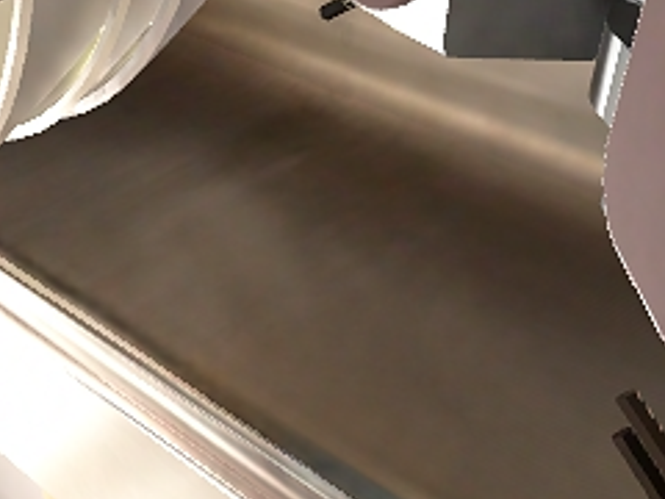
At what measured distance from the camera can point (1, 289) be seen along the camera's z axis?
44.0cm

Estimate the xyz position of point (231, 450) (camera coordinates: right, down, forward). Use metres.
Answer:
(-0.034, 0.067, 0.372)

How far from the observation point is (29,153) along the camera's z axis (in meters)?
0.50

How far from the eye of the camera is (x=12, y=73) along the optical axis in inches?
4.75

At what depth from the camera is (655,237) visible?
0.08 meters

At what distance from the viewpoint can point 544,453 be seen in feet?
1.19

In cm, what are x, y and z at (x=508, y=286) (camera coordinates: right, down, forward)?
(6.3, 1.4, 43.0)

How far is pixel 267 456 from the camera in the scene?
360 millimetres

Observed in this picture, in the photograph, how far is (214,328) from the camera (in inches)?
15.90

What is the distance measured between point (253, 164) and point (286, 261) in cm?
7.4

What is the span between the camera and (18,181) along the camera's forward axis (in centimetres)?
48.2

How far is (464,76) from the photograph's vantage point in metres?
0.51

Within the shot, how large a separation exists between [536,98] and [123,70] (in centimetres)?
35.4

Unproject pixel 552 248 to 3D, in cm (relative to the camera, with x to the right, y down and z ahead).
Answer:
(8.2, -0.1, 45.0)
